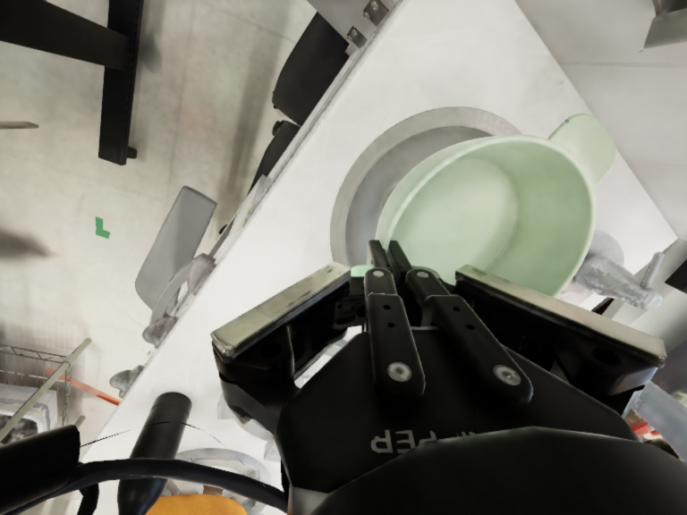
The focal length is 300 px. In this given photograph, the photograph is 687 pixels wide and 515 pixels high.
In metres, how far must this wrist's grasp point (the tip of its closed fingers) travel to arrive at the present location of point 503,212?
0.10

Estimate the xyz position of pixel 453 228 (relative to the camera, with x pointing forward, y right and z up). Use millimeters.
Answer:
(205, 71, 19)

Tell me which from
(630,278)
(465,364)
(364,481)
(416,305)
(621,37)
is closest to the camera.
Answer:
(364,481)

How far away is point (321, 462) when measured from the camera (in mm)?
60

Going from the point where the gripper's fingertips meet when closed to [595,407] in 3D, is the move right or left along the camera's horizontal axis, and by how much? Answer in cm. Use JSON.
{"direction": "right", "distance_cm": 4.0}

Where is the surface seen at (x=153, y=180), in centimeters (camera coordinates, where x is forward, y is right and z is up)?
(98.9, -64.9, 26.1)

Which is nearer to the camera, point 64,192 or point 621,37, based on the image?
point 621,37

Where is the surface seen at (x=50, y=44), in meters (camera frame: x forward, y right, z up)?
(0.534, -0.550, 0.398)

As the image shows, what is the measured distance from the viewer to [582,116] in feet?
0.48

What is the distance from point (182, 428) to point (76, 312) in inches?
51.61

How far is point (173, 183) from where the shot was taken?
1003 millimetres

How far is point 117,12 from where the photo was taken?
29.12 inches

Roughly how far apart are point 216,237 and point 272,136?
419 mm

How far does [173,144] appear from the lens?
0.95 meters

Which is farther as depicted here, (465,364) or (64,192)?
(64,192)

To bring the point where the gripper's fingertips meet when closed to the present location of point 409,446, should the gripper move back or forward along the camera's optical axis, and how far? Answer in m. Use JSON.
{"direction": "back", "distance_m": 0.109}

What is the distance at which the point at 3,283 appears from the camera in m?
1.06

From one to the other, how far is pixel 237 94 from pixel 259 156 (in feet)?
0.63

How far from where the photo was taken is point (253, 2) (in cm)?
83.6

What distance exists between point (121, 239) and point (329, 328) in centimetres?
123.8

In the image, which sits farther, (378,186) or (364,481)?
(378,186)

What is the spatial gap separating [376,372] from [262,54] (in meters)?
1.06

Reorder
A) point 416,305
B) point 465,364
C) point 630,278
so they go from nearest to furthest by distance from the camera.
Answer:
point 465,364, point 416,305, point 630,278

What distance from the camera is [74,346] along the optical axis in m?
1.21

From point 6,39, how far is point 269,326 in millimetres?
733

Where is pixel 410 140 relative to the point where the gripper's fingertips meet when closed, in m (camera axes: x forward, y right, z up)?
(0.061, 0.029, 0.087)

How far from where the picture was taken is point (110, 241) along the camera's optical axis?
41.45 inches
